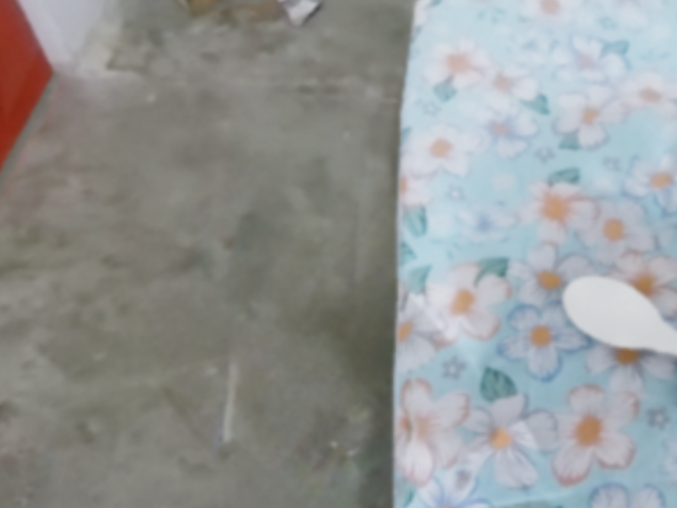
the large white spoon at pixel x=634, y=323 distance to camera: 27 inches
the point at x=634, y=332 z distance from camera: 27 inches
estimated depth of the point at x=8, y=113: 64 inches
the point at x=582, y=287 camera depth: 28 inches
the point at x=282, y=17 range from camera: 69 inches
